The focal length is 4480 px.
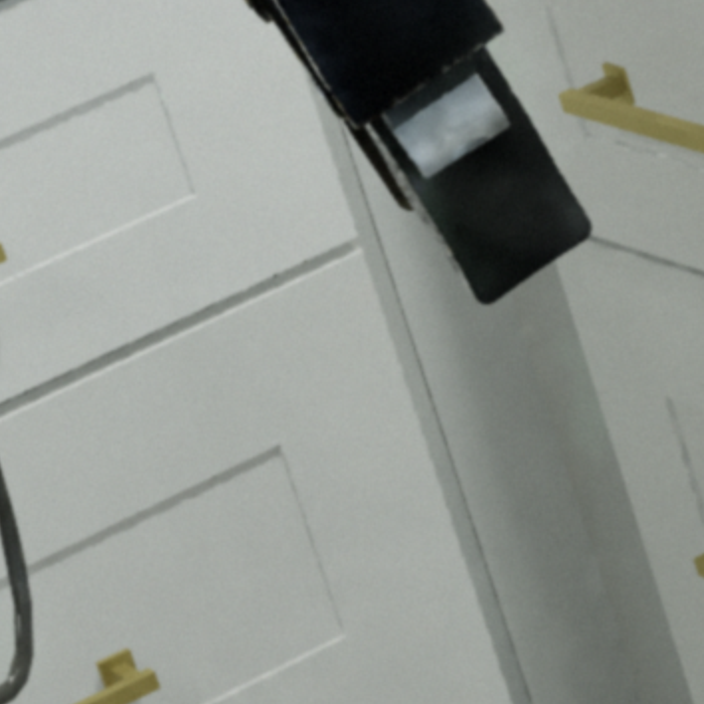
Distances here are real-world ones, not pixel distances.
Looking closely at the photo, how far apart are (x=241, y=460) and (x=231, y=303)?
0.262ft

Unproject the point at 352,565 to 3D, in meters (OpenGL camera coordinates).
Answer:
(0.001, -0.110, -2.308)

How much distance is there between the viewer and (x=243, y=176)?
224.3cm

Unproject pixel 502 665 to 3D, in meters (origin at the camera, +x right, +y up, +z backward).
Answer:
(0.080, -0.166, -2.381)

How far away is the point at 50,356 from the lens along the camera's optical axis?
2.21 metres

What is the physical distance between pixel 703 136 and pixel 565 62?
6.78 inches

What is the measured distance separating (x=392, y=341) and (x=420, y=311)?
0.03 metres

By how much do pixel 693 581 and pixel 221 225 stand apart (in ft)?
0.97

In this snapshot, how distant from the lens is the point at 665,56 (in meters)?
2.02

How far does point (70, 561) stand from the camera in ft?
7.36

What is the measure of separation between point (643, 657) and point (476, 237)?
1.72 meters

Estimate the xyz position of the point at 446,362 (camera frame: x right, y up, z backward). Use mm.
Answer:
(49, -6, -2332)

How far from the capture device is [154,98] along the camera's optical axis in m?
2.22

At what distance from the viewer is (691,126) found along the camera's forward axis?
1.97 meters

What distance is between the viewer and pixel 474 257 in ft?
2.25

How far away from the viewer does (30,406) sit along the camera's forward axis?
221.3 centimetres

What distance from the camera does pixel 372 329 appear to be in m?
2.29
